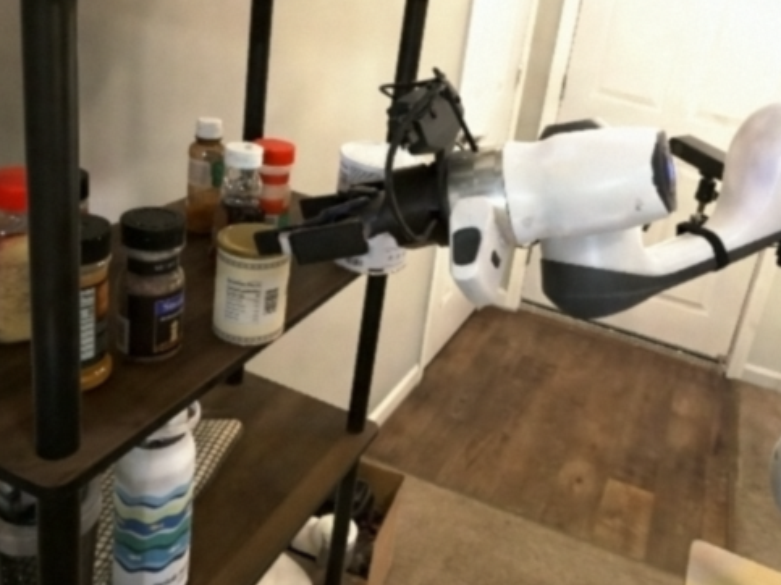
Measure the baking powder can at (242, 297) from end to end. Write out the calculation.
Real size ~ 6.6 cm
Endpoints: (215, 295), (286, 302)
Size in the image = sqrt((286 - 215)**2 + (302 - 295)**2) = 71 px
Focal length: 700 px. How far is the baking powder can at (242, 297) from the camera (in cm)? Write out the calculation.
Depth = focal length * real size / size in the image = 700 * 6.6 / 71 = 65.1 cm
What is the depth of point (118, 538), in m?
0.731
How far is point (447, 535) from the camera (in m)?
1.878
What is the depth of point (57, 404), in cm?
48.8
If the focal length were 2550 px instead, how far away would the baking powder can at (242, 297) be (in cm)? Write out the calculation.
Depth = focal length * real size / size in the image = 2550 * 6.6 / 71 = 237.0 cm
